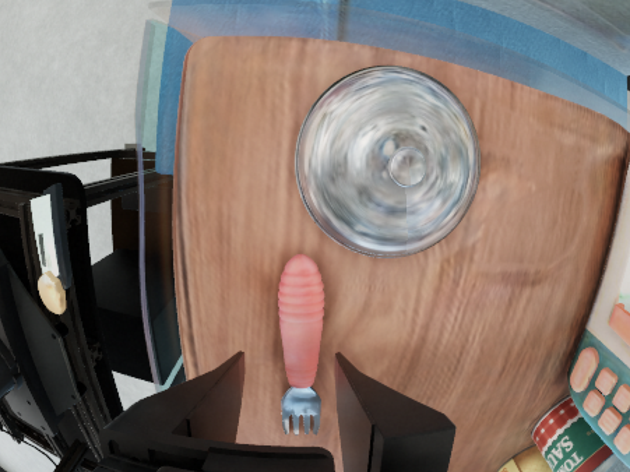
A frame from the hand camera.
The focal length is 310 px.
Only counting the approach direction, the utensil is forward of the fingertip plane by 1 cm.
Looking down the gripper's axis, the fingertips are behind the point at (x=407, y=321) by 2 cm.
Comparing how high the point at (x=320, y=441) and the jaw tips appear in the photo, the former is lower.
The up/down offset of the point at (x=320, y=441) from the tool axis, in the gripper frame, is 9 cm down.
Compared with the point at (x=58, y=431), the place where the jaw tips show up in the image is higher.
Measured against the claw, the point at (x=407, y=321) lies right.
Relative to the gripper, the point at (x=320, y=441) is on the right.
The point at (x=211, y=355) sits 6 cm from the gripper's fingertips.
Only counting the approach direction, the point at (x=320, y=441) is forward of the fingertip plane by 6 cm.
